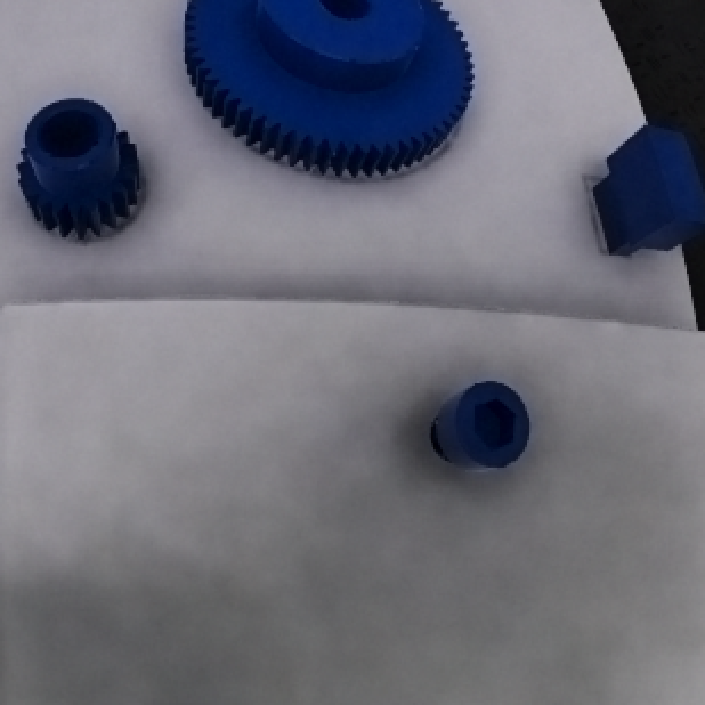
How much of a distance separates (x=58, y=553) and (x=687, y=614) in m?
0.120

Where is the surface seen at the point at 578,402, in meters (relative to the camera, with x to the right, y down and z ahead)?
(0.043, 0.008, 0.119)

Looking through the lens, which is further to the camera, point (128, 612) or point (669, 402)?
point (669, 402)

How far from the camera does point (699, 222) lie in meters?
0.123

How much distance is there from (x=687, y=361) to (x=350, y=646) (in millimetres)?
91

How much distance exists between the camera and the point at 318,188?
0.427 feet

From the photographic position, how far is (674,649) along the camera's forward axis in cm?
11.4

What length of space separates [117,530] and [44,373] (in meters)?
0.028

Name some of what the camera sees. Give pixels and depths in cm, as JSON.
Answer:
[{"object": "blue screw", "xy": [489, 434], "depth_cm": 10.1}]

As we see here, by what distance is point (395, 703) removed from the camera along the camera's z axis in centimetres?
9.6

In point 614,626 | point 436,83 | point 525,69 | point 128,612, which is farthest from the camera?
point 525,69

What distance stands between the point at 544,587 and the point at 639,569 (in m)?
0.023

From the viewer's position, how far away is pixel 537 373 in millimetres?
117

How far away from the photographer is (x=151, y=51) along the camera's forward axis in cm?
13.0

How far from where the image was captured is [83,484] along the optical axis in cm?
9.2

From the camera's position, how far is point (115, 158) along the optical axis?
105 mm

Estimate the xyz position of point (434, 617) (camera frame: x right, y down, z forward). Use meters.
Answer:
(0.015, 0.042, 0.101)

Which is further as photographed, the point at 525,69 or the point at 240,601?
the point at 525,69
